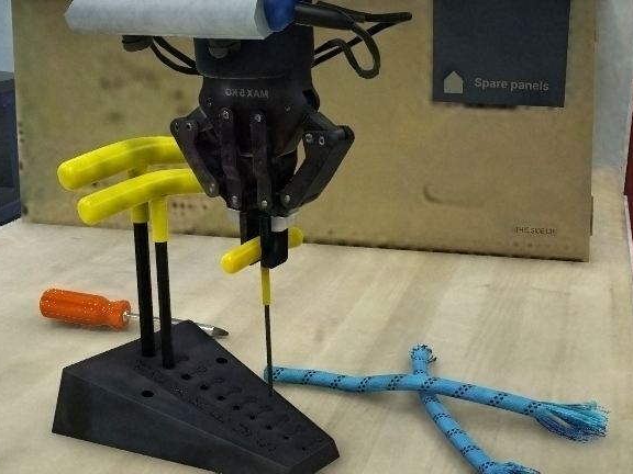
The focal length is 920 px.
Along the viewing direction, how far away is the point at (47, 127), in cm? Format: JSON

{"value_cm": 123.1}

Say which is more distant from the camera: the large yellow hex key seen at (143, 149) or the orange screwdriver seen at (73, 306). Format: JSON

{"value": "orange screwdriver"}

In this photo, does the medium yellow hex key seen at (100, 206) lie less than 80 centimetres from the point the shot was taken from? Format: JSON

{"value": true}

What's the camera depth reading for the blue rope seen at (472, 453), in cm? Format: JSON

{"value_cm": 63.8}

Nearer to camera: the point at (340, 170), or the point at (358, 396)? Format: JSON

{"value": "point at (358, 396)"}

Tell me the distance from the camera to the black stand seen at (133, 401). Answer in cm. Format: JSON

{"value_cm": 66.5}

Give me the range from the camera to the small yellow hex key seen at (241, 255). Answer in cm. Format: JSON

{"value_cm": 59.4}

